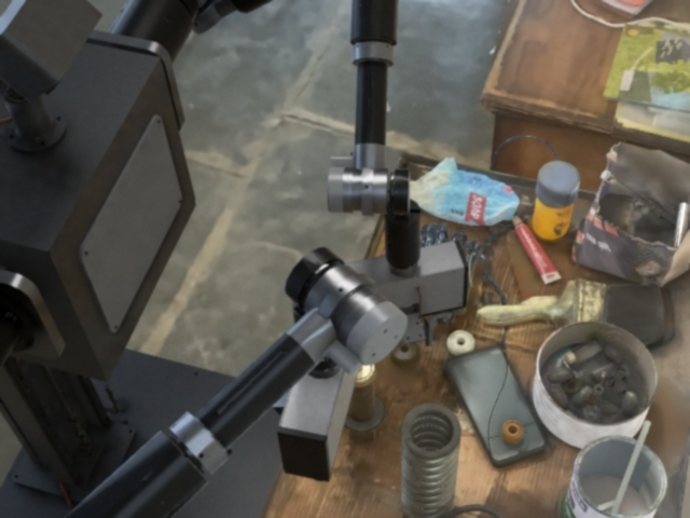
From where this photo was taken, how far away is the spot at (39, 175)? Round it. Tell me briefly. Answer: 1.2 m from the camera.
Looking at this photo, what's the depth of the spot at (141, 101)? Round it. Answer in a sentence. Answer: The depth is 1.3 m.
What's the distance from my viewpoint to the wide paint brush seen at (638, 311)? Round it. Tell me briefly. Answer: Approximately 1.4 m.
